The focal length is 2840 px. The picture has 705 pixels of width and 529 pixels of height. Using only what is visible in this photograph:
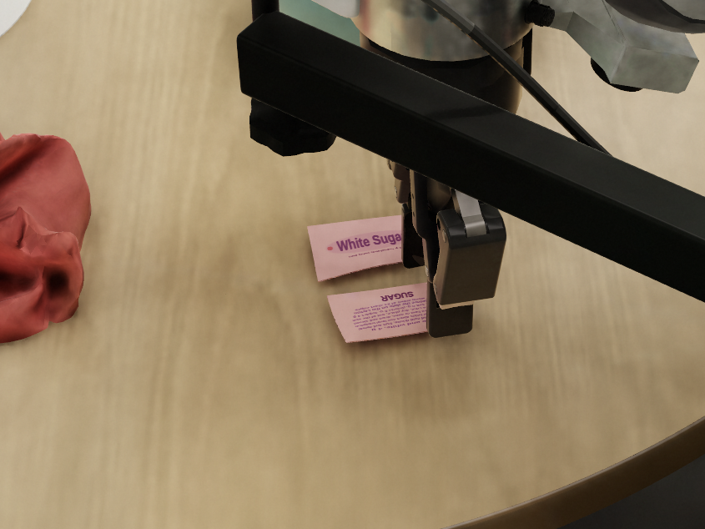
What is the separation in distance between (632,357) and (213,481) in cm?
21.3

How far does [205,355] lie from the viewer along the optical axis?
53.86 inches

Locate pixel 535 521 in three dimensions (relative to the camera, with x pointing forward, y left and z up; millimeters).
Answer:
(1303, -84, -118)

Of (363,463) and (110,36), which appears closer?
(363,463)

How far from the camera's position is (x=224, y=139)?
1.485 meters

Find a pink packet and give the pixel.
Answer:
(354, 316)

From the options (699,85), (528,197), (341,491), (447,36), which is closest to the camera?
(528,197)

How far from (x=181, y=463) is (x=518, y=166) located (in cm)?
48.1

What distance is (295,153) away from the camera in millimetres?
931

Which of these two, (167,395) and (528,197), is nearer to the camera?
(528,197)

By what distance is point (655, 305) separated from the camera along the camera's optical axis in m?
1.387

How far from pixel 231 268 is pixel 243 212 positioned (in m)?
0.042

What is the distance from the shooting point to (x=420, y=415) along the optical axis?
1336 mm

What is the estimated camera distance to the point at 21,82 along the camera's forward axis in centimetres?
152.3

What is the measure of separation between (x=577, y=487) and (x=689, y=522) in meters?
0.960

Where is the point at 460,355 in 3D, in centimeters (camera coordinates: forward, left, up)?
(136.4, -5.2, -4.4)

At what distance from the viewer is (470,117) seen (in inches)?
34.76

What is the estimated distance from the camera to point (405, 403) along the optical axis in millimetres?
1342
